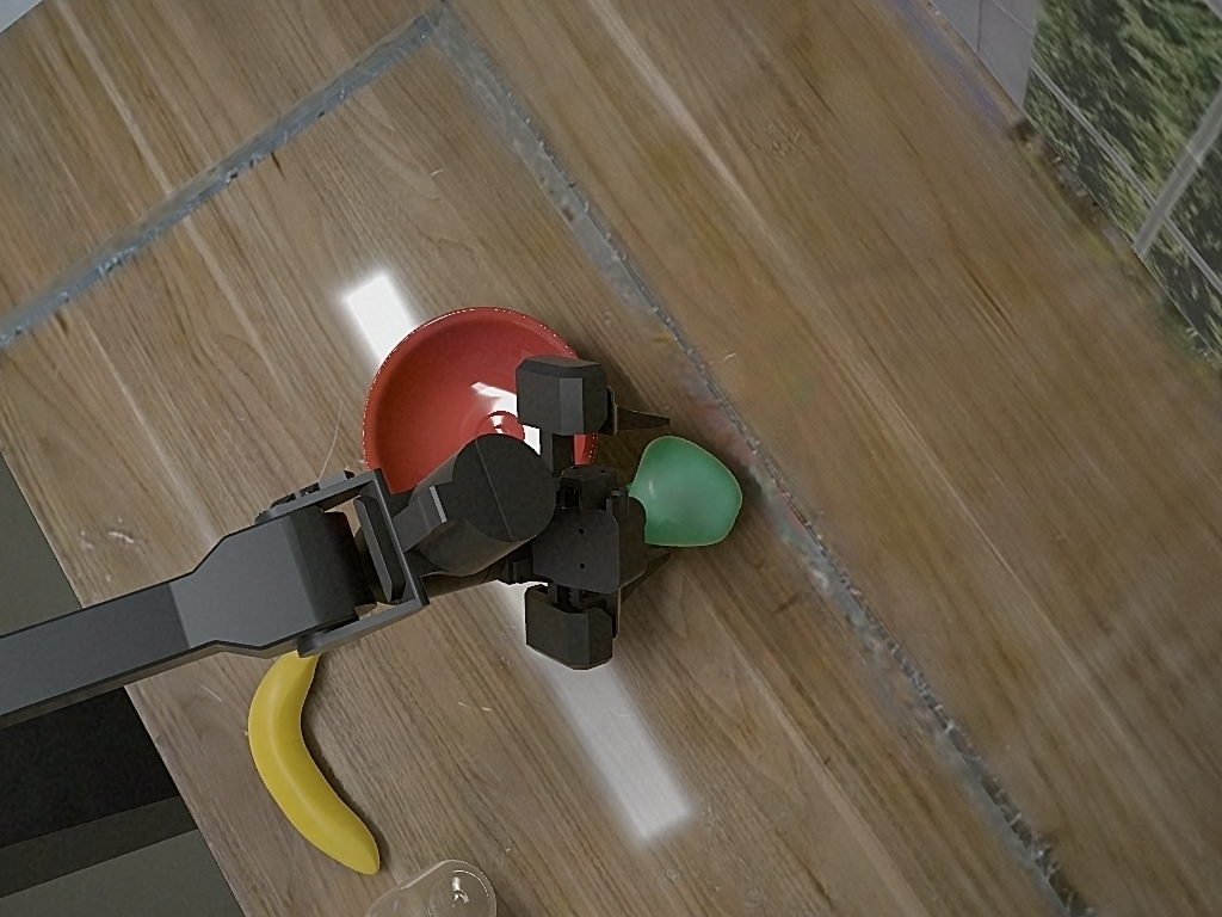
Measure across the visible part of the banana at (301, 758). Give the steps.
Physical span ≈ 13.4 cm
Opposite edges: (274, 663), (330, 855)
Apparent span = √((330 − 274)² + (855 − 663)²) = 200 px
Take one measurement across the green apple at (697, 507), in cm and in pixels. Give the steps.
Physical span ≈ 7.0 cm
Opposite edges: (636, 475), (732, 526)
Apparent span = √((732 − 636)² + (526 − 475)²) = 109 px
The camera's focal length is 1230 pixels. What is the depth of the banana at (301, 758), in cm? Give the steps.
Depth = focal length × physical span ÷ apparent span = 1230 × 13.4 ÷ 200 = 82.4 cm
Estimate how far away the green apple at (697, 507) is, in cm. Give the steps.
Depth = focal length × physical span ÷ apparent span = 1230 × 7.0 ÷ 109 = 79.0 cm
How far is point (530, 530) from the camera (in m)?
0.604
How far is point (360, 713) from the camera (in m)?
0.855
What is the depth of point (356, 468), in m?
0.875
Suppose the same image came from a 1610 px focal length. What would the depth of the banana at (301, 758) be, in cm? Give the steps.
Depth = focal length × physical span ÷ apparent span = 1610 × 13.4 ÷ 200 = 107.9 cm
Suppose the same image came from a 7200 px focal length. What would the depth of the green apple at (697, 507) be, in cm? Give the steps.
Depth = focal length × physical span ÷ apparent span = 7200 × 7.0 ÷ 109 = 462.4 cm
